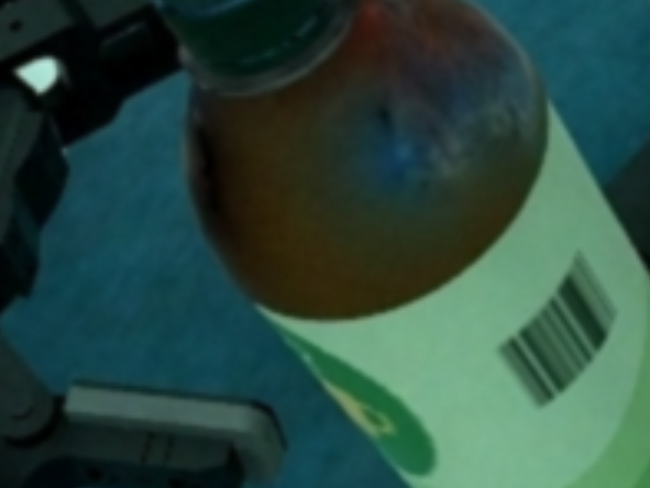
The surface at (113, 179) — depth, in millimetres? 620 millimetres
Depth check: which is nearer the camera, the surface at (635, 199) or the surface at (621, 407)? the surface at (621, 407)
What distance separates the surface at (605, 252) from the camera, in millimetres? 407 millimetres
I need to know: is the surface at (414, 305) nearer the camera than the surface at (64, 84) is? yep
